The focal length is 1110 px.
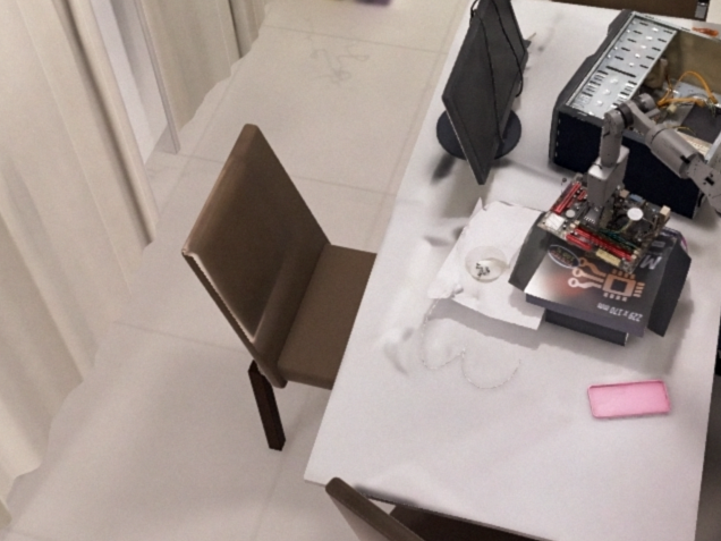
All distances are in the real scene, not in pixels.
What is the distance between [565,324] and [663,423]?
0.304m

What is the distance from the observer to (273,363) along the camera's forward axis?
2.809 meters

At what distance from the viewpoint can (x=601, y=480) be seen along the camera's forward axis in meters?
2.263

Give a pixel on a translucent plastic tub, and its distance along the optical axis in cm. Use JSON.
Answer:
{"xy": [486, 254], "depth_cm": 255.1}

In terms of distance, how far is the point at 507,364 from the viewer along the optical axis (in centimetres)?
244.0

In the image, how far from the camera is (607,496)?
224.2 cm

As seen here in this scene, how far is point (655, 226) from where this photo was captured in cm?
241.9

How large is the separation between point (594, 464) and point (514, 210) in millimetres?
655

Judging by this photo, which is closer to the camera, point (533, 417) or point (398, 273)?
point (533, 417)

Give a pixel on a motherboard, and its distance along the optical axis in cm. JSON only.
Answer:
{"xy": [630, 218], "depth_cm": 237.6}

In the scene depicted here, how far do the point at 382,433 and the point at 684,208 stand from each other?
2.984 feet

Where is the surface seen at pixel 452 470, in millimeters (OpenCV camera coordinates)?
(190, 409, 2298)

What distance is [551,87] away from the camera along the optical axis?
2942mm

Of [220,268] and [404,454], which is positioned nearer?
[404,454]

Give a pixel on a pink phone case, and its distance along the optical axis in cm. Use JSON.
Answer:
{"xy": [652, 390], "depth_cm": 237.6}

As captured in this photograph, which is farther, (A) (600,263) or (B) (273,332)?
(B) (273,332)

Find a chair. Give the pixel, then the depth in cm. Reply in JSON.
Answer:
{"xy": [260, 289], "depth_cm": 275.4}

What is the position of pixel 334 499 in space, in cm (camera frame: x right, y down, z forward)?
(-4.9, 43.9, 215.0)

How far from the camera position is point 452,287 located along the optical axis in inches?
98.93

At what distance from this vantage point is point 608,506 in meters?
2.228

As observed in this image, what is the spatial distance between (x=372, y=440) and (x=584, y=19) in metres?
1.422

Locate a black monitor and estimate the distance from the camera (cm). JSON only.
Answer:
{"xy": [474, 136], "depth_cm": 259.4}
